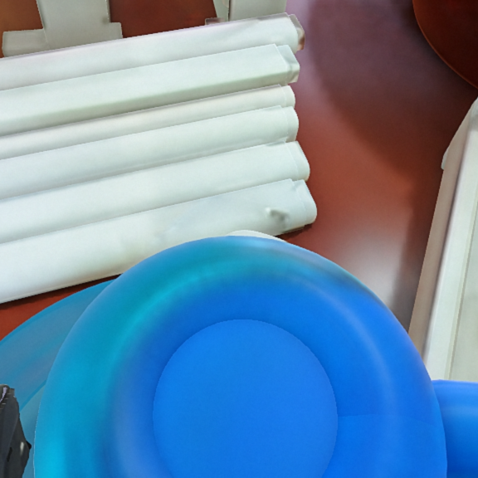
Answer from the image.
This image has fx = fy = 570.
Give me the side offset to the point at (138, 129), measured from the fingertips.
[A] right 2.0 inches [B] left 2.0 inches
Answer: B
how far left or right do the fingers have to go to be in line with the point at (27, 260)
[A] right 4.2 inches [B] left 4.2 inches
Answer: B
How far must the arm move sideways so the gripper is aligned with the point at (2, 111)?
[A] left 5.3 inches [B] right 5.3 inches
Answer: A
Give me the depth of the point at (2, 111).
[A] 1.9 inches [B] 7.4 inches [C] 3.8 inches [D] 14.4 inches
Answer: D
